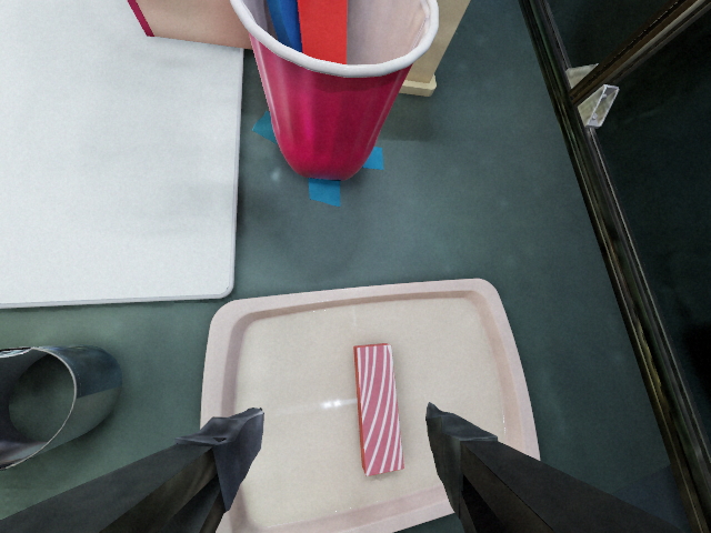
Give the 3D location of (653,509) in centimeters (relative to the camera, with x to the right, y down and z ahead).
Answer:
(23.6, 19.2, 20.4)

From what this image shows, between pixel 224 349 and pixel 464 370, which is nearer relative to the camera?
pixel 224 349

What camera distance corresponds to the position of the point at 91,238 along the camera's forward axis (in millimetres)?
167

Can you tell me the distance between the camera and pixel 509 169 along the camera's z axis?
26.4 centimetres

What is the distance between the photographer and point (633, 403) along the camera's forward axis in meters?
0.223

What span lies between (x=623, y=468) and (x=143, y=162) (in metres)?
0.439

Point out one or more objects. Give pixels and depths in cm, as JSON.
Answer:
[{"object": "metal biscuit cutter", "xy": [94, 388], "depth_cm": 13.5}]

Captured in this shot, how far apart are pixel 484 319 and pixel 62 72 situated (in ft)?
1.224

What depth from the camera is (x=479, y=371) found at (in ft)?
0.653

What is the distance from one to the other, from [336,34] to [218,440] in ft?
0.671

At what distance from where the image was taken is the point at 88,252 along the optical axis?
165mm

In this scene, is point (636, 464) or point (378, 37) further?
point (636, 464)

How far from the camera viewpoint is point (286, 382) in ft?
0.559

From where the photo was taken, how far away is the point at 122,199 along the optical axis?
17.7cm

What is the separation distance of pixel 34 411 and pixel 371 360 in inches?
7.66

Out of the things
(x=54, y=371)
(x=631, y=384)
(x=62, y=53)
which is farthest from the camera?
(x=631, y=384)

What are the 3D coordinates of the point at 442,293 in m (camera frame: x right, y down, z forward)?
(0.069, 0.022, 0.203)

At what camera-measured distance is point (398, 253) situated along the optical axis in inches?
8.46
